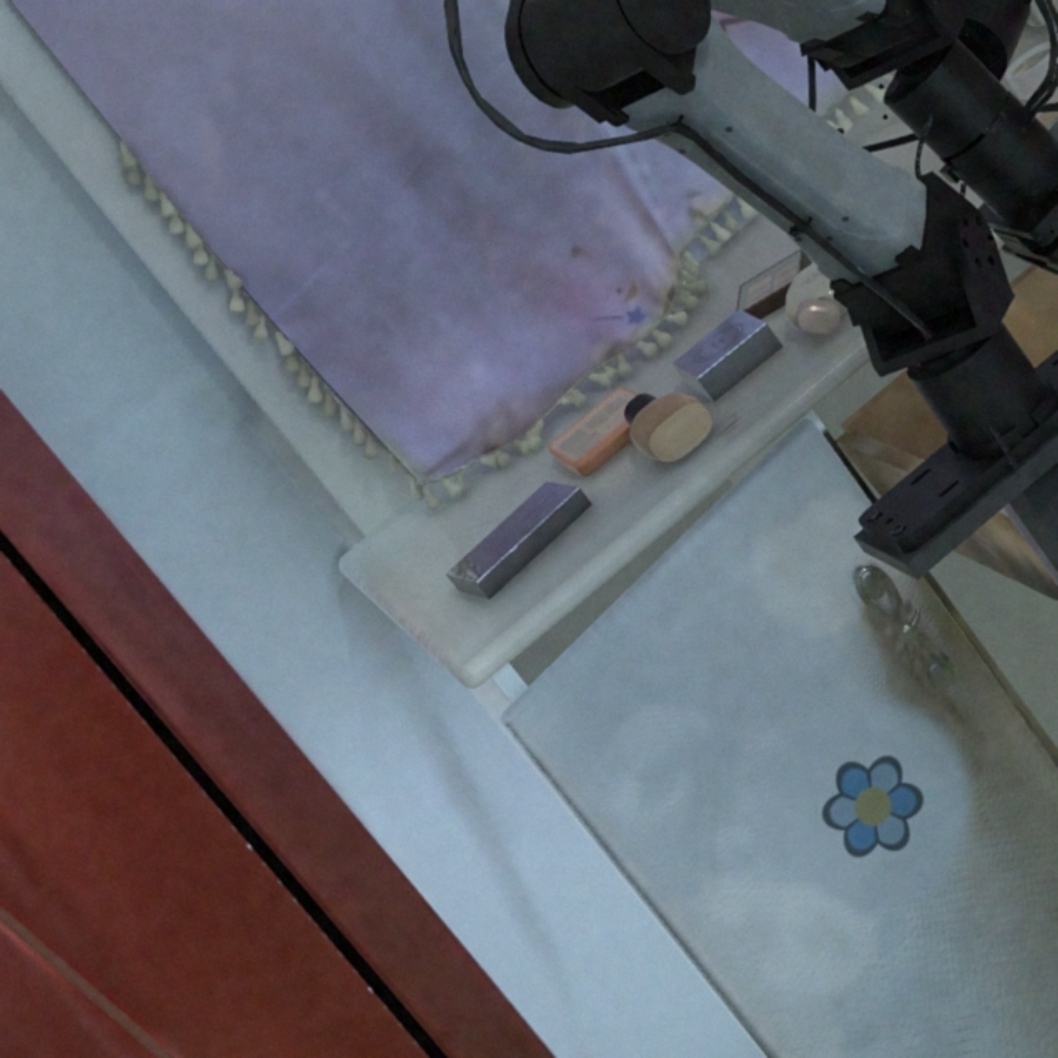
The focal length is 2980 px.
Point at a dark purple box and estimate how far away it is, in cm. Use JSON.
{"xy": [543, 514], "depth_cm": 209.3}
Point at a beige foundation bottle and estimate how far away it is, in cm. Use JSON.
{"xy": [666, 433], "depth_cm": 204.7}
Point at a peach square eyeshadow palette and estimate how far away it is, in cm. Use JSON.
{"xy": [572, 447], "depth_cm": 217.5}
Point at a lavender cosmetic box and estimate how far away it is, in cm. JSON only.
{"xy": [711, 367], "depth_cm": 210.4}
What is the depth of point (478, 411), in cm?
228.1
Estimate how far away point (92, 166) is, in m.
2.243
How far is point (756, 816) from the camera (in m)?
2.091
